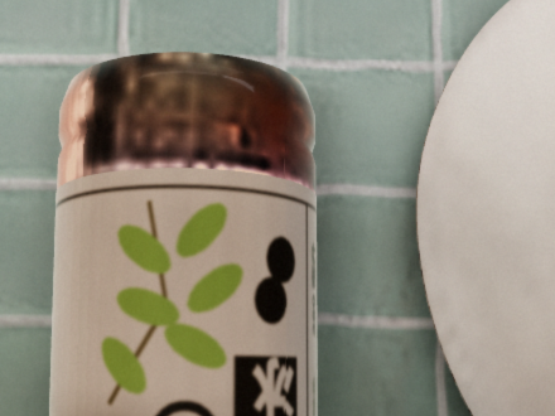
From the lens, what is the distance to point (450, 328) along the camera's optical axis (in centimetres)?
22.5

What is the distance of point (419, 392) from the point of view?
0.233m

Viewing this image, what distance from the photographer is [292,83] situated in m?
0.194

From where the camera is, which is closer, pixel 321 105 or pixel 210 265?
pixel 210 265

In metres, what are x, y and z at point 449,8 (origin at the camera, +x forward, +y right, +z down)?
(0.258, 0.051, -0.059)

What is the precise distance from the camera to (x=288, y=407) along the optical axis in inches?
6.92

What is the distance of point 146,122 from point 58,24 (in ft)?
0.278

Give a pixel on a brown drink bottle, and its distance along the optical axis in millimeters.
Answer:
[212, 284], 171 millimeters

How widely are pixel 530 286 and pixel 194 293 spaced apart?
11.1cm

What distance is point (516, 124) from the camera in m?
0.248

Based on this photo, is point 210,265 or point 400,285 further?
point 400,285

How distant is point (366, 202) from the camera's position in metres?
0.243

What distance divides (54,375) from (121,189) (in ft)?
0.147

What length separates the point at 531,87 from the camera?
25.0 centimetres

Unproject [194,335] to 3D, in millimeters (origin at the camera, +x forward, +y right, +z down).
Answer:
(168, -17, 26)

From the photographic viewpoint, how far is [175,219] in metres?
0.172

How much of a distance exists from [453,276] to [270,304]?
0.240ft
